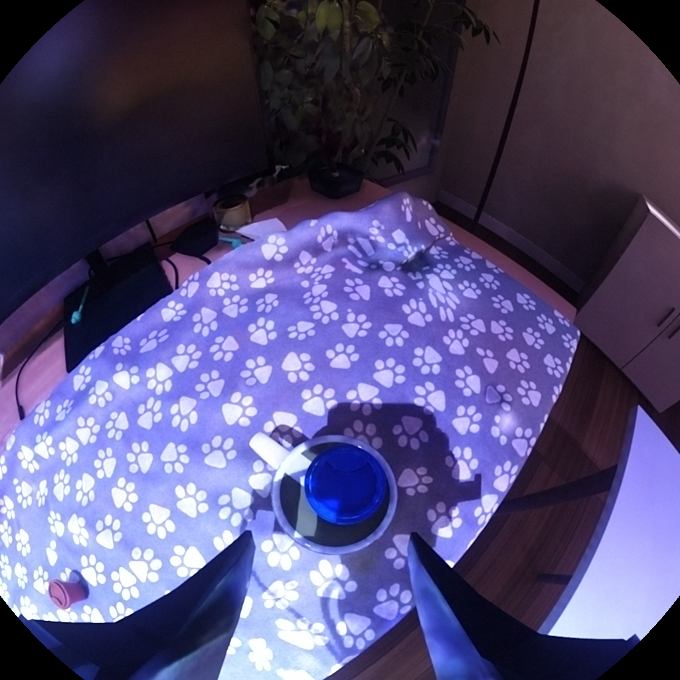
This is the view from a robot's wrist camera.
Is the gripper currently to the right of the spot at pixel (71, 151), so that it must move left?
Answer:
Yes
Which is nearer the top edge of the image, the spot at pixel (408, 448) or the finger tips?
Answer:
The spot at pixel (408, 448)
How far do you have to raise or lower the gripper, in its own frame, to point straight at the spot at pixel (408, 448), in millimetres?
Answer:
Down: 60 millimetres
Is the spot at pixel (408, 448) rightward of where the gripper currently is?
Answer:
Yes
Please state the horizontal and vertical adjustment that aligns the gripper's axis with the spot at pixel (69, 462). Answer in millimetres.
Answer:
Left: 312 millimetres, down: 92 millimetres
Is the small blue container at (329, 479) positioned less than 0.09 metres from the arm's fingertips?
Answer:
Yes
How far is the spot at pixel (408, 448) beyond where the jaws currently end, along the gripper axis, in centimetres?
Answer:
About 16.3 centimetres
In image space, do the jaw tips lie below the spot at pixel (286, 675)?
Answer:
No
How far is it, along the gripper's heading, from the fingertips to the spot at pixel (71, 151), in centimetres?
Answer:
About 13.5 centimetres
